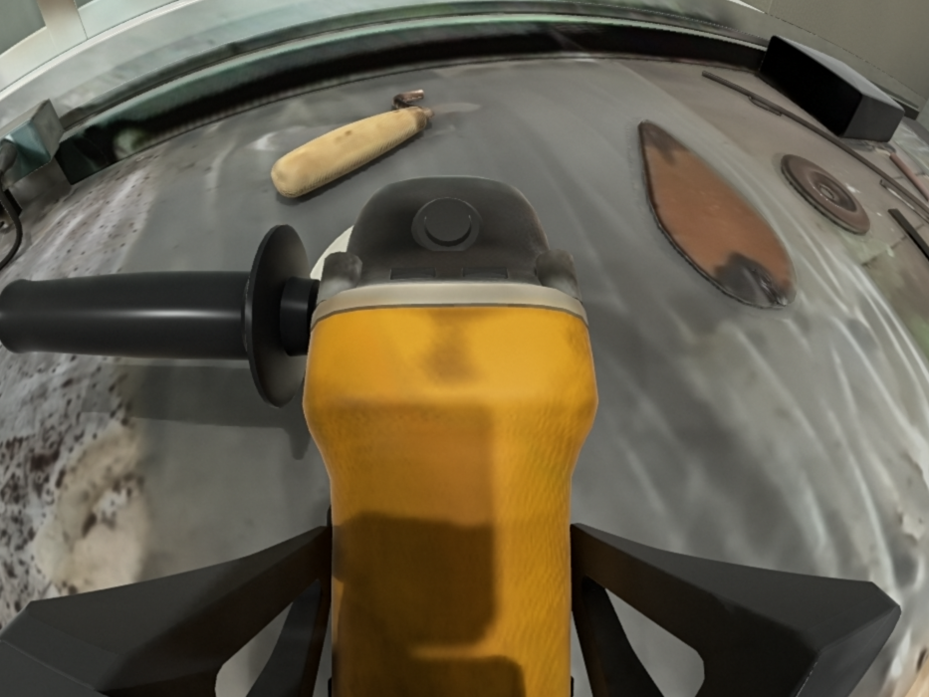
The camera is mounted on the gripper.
The orange-brown teardrop plate @ (x=742, y=240) lies roughly 306 mm from the fingertips.
